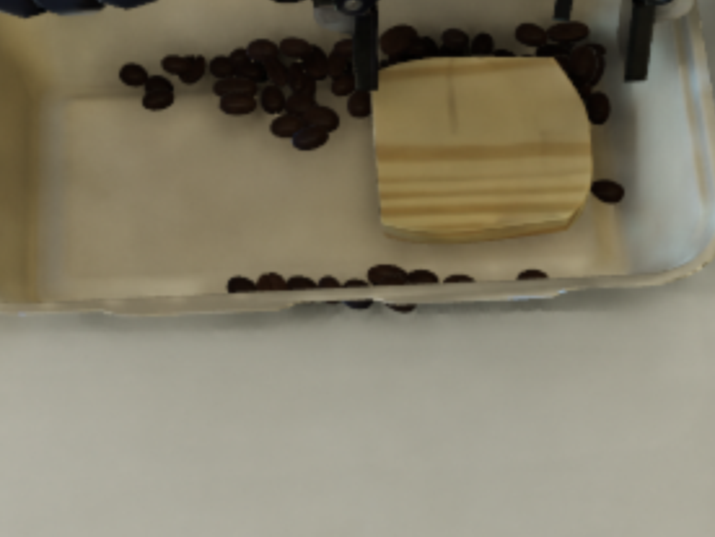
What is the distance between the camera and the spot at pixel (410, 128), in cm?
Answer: 94.2
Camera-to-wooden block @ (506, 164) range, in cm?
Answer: 93.5
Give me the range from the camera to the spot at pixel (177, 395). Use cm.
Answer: 90.0
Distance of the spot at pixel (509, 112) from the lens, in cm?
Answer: 94.5
